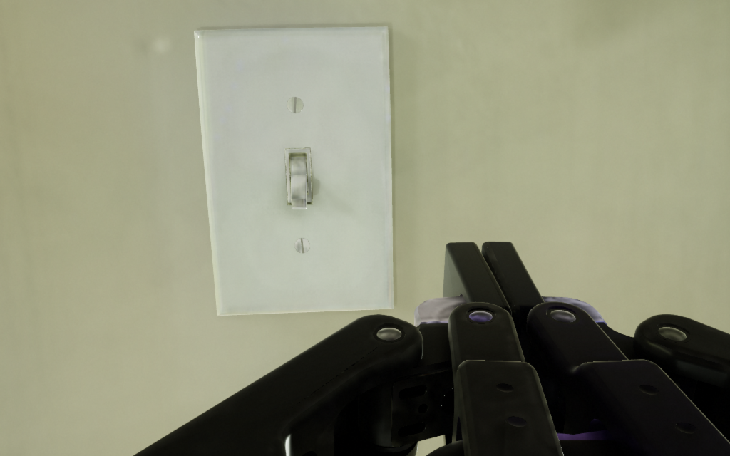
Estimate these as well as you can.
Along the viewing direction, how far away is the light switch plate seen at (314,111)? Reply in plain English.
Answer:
About 27.7 cm from the camera.
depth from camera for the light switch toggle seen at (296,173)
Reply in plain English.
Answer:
Estimated at 28.1 cm.
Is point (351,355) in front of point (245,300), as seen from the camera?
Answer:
Yes.
